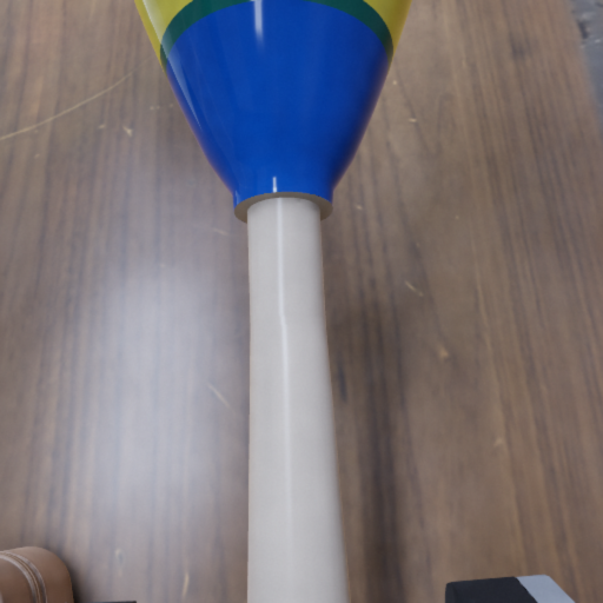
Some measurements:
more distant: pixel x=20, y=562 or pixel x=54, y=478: pixel x=54, y=478
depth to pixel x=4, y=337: 212 mm
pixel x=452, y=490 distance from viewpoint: 196 mm
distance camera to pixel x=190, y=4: 83 mm
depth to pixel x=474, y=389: 209 mm
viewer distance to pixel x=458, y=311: 220 mm
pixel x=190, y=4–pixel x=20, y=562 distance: 158 mm
